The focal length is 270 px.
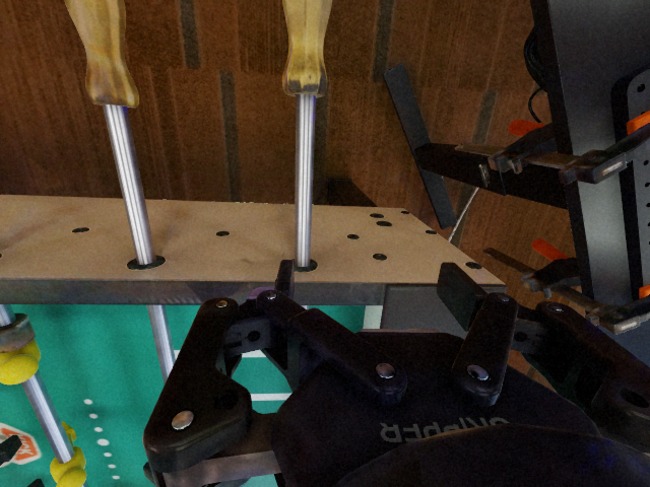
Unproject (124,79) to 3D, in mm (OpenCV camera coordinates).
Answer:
(-149, -122, 204)

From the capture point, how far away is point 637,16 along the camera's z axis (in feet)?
0.809

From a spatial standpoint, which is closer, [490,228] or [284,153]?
[284,153]

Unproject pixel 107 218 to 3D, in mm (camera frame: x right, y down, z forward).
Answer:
(-303, -35, 382)

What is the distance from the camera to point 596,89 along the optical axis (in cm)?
26.7

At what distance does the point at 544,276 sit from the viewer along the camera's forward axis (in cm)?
42.6

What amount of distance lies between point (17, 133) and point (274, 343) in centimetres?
135.6

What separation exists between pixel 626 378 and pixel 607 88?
32.7cm

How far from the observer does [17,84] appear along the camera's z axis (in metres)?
0.872

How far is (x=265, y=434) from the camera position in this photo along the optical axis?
0.227 ft

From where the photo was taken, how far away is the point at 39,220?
36.1cm

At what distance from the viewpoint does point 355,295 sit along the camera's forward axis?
0.835ft

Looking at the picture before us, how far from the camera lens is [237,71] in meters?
0.897

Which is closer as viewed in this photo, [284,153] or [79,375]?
[79,375]

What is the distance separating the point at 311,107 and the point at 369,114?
2.771 ft

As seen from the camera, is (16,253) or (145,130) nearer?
(16,253)
